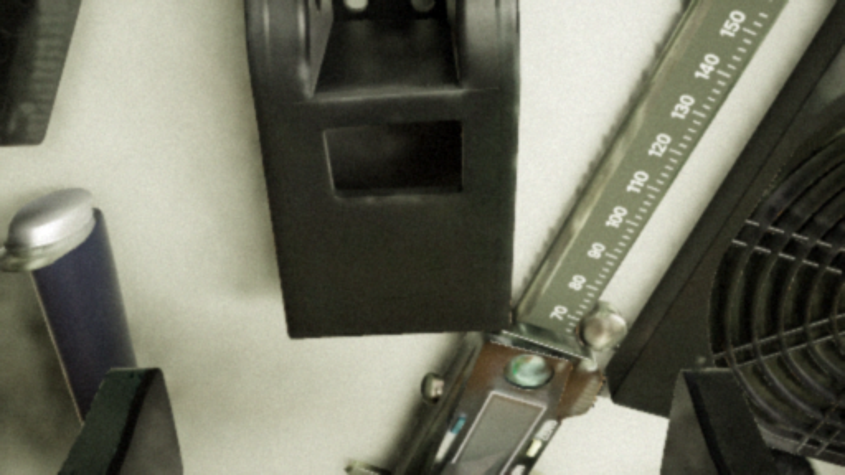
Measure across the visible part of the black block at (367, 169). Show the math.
Physical span ≈ 4.5 cm
Edges: (262, 169), (516, 169)
Span in pixels = 516 − 262 = 254 px
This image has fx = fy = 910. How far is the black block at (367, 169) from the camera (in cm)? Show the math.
Depth = focal length × physical span / span in pixels = 910 × 4.5 / 254 = 16.1 cm
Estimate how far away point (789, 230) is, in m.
0.21
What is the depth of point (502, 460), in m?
0.24
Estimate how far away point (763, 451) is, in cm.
10.9
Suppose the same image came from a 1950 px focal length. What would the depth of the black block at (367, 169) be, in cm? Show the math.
Depth = focal length × physical span / span in pixels = 1950 × 4.5 / 254 = 34.5 cm
